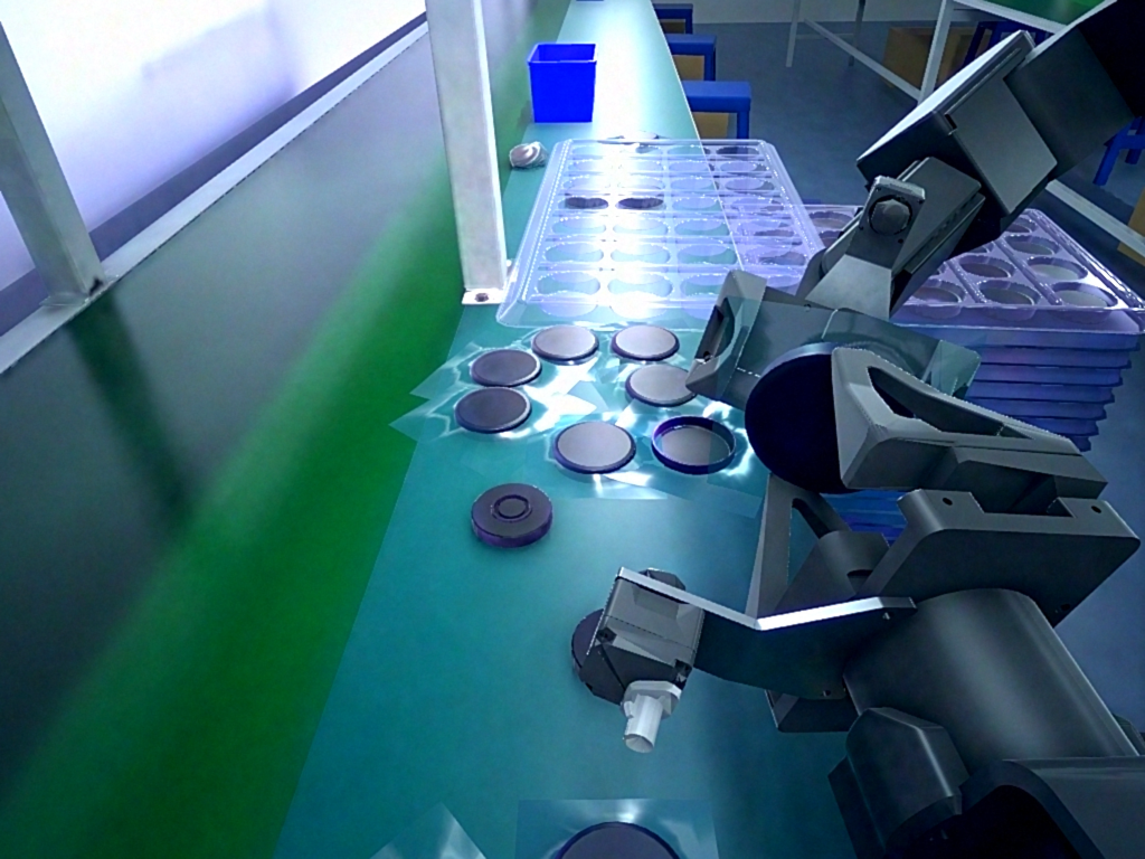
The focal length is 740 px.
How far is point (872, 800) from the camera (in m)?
0.187
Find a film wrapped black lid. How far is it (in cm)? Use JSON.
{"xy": [692, 468], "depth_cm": 53.9}
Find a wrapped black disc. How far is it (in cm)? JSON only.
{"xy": [466, 434], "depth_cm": 58.0}
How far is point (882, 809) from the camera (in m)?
0.182
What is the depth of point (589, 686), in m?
0.199
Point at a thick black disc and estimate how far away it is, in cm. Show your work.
Position in the image: (504, 510)
Endpoints: (471, 515), (552, 515)
Span in pixels = 552 - 471 = 81 px
Physical span ~ 5.4 cm
Distance from the camera = focal length * physical span / span in pixels = 740 * 5.4 / 81 = 49.3 cm
